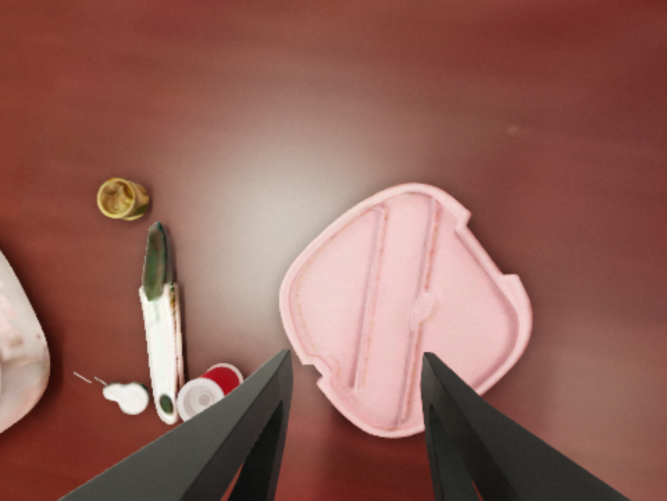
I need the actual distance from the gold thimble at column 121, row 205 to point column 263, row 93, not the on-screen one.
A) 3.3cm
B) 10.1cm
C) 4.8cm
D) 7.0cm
B)
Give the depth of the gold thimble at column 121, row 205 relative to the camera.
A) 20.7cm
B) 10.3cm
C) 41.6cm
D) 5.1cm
A)
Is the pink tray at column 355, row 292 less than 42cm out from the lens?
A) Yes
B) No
A)
